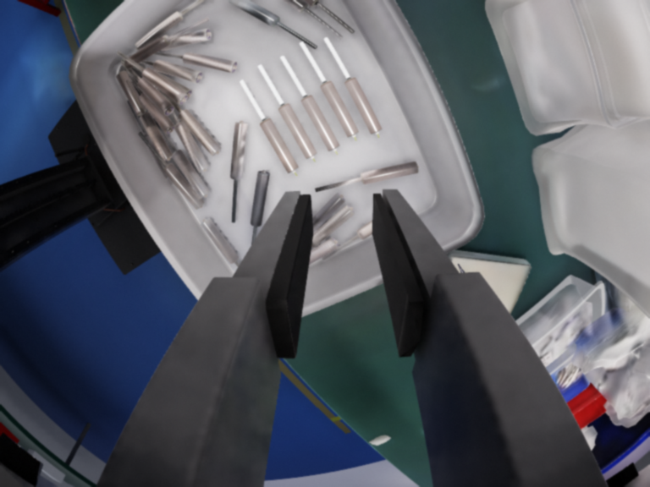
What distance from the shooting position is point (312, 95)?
214 mm

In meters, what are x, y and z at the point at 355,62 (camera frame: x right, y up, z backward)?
(0.024, 0.145, -0.202)

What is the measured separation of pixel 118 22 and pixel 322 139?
207 millimetres

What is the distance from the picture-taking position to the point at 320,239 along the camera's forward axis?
25.3cm

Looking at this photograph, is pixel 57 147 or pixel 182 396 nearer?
pixel 182 396

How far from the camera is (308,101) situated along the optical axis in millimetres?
206

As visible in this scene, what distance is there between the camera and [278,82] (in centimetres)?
20.9

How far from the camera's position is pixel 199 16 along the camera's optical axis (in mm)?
180

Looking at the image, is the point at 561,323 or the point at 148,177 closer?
the point at 148,177

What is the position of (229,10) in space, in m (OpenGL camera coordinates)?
(-0.080, 0.196, -0.180)

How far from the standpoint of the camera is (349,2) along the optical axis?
174mm

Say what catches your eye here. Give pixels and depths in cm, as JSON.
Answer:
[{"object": "metallic cylinder", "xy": [240, 135], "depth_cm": 21.7}, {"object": "grey cylinder", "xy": [259, 204], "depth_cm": 24.0}]

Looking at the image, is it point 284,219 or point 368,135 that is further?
point 368,135

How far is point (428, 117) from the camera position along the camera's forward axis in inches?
7.56

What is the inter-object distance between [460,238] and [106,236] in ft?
2.821

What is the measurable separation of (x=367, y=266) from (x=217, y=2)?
0.266 metres

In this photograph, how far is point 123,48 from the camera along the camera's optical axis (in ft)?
0.579

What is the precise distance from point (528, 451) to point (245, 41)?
268mm
